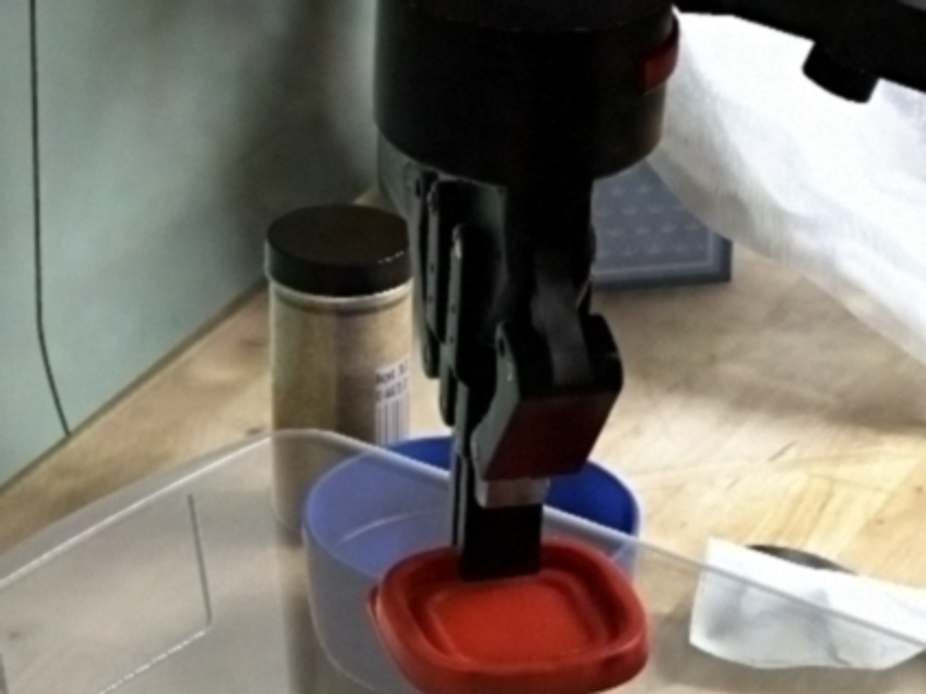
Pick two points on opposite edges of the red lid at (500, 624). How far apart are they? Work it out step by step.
Physical size ≈ 7.0 cm
Edge pixels: (379, 636), (645, 610)
Apparent size = sqrt((645 - 379)^2 + (636 - 610)^2) = 267 px
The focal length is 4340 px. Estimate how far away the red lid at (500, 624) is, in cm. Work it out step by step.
Distance = focal length * physical size / apparent size = 4340 * 7.0 / 267 = 113.8 cm
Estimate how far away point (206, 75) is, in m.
1.591
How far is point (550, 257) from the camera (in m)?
1.080
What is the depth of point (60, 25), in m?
1.477
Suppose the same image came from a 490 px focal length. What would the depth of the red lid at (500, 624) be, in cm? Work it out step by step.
Distance = focal length * physical size / apparent size = 490 * 7.0 / 267 = 12.8 cm
